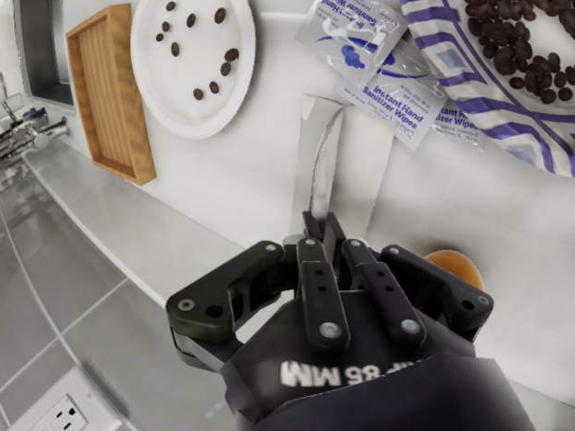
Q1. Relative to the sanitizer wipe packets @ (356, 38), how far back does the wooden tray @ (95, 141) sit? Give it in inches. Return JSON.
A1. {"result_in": 8.4}

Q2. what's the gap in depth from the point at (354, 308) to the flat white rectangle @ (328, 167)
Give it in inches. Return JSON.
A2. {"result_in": 2.7}

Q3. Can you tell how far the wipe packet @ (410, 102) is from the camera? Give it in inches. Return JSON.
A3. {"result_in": 5.3}

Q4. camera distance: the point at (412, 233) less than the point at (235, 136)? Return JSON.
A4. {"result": true}

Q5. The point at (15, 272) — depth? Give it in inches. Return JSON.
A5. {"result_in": 9.0}

